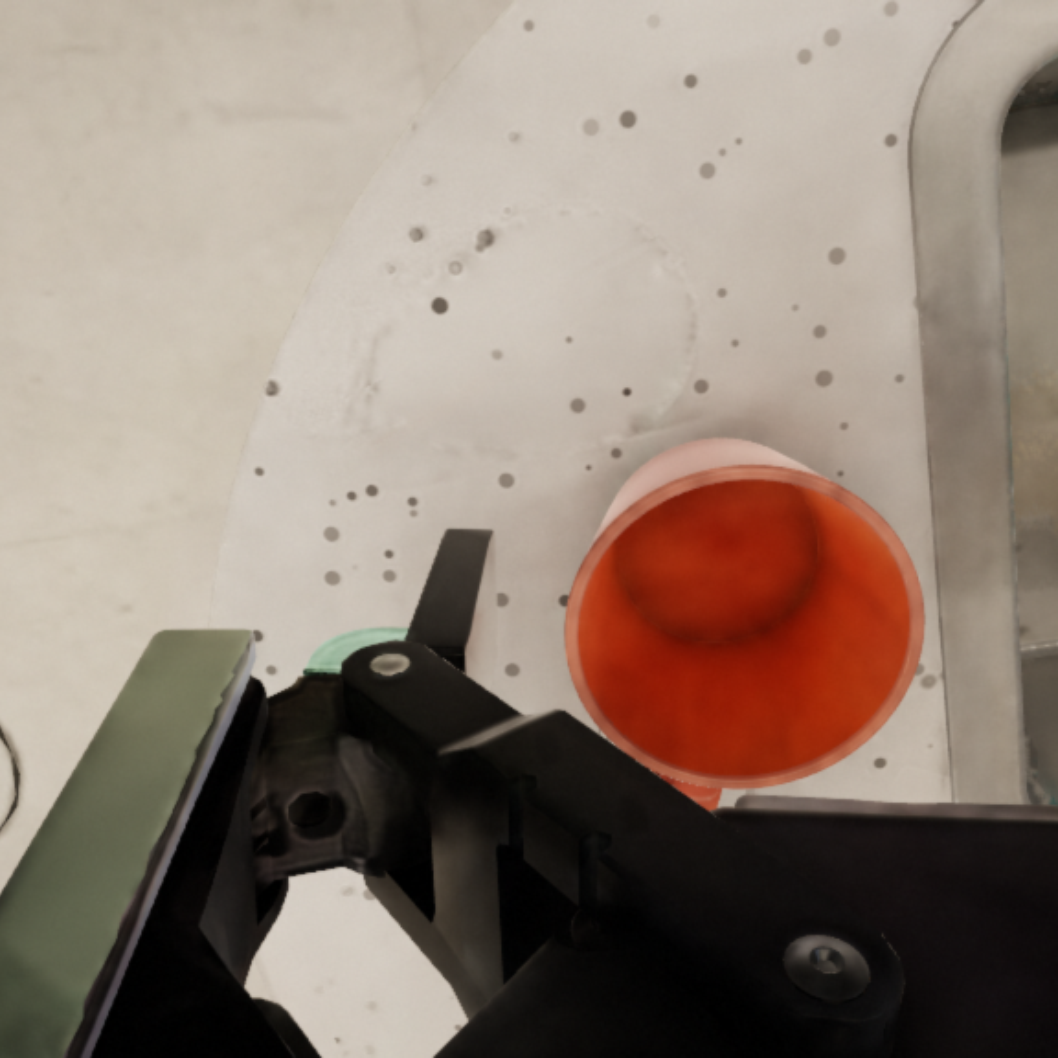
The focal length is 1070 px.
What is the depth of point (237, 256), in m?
0.75
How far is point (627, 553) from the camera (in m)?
0.21
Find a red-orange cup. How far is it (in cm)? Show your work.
Position in the image: (785, 673)
Opposite edges: (600, 525), (883, 724)
Apparent size = sqrt((883 - 600)^2 + (724 - 525)^2) = 346 px
Actual size: about 5.9 cm
Distance from the camera = focal length * actual size / apparent size = 1070 * 5.9 / 346 = 18.2 cm
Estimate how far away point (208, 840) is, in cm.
9.1
